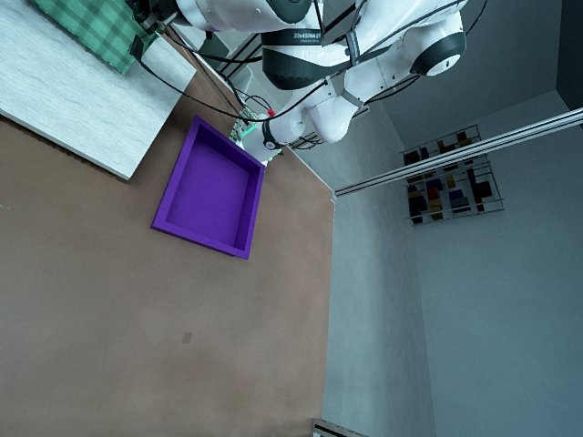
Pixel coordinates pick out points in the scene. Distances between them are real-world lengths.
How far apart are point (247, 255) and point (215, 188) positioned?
255 millimetres

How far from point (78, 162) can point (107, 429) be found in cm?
58.1

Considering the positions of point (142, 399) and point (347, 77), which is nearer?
point (142, 399)

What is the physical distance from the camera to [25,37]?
460 millimetres

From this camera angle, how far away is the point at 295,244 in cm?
108.9

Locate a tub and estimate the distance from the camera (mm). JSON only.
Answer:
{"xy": [220, 182], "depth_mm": 836}

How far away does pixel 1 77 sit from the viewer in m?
0.424

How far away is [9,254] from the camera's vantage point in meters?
0.439

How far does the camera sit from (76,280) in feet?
1.644

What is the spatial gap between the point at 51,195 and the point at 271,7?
0.572m

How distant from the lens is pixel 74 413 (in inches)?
18.01

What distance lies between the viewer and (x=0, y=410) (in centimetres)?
39.6

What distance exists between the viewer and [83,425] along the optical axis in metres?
0.463

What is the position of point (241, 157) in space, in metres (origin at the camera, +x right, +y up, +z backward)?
(-0.183, 0.226, -0.868)

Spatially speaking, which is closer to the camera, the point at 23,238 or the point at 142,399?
the point at 23,238

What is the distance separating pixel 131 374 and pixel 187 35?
1.560m

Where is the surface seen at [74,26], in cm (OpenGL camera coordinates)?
(-45.5, 40.2, -49.4)

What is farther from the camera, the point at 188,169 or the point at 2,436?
the point at 188,169
